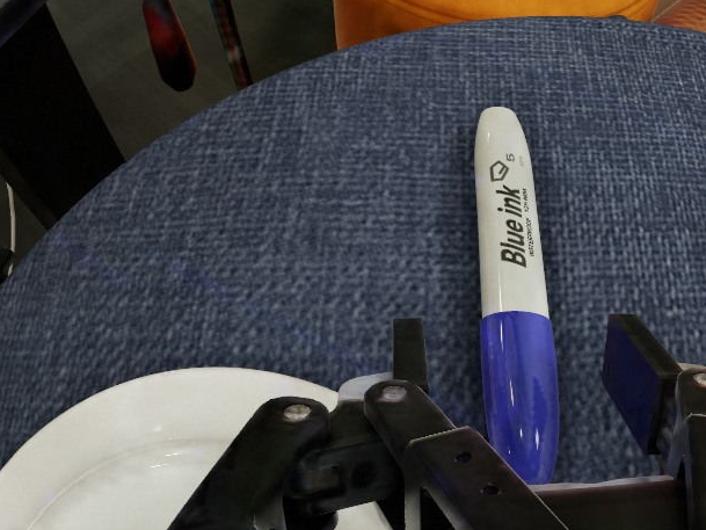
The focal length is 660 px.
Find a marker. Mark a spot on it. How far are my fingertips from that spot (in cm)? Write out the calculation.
Where the fingertips would meet: at (513, 345), depth ≈ 17.8 cm
Marker: at (502, 153), depth ≈ 21.9 cm
Forward = object depth - fingertip depth = 21.9 - 17.8 = 4.1 cm
Right of the fingertips ≈ 0.1 cm
Down from the fingertips ≈ -6.4 cm
Distance = √(forward² + right² + down²) = √(4.1² + 0.1² + (-6.4)²) = 7.6 cm
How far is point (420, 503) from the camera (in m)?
0.10
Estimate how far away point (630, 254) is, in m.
0.23
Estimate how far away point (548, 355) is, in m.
0.19
